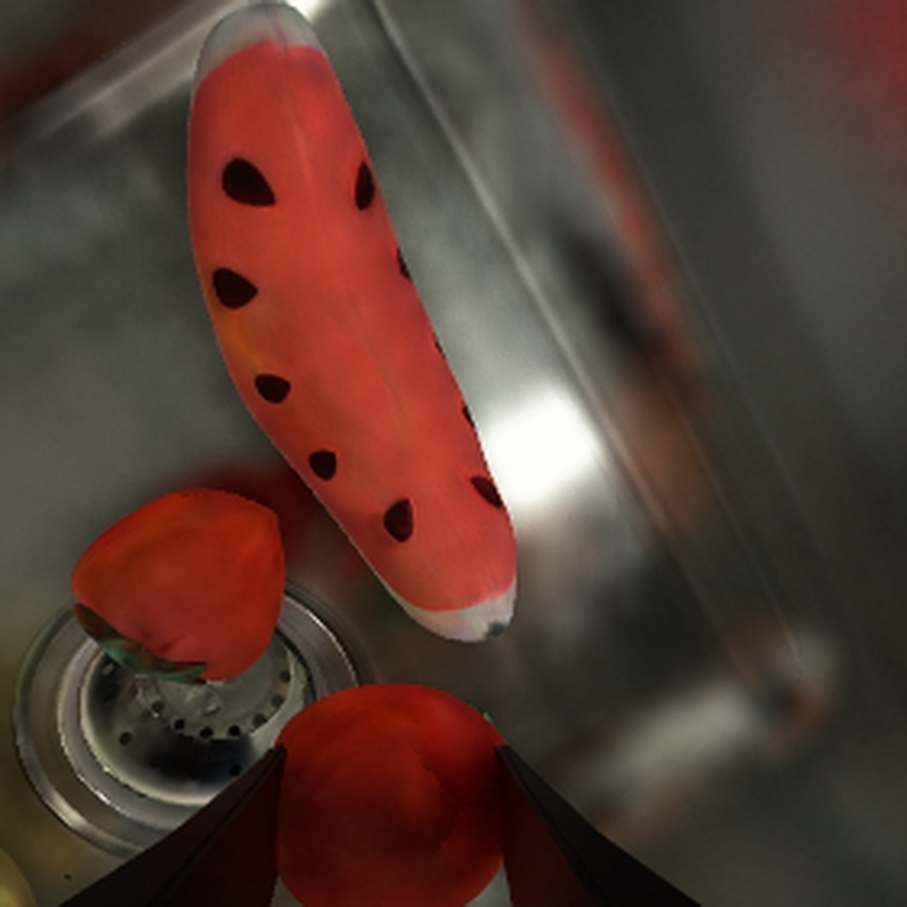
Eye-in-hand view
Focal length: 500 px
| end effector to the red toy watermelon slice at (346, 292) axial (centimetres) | 4.9 |
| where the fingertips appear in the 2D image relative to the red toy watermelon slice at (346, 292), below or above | below |
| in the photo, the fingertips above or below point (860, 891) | above |
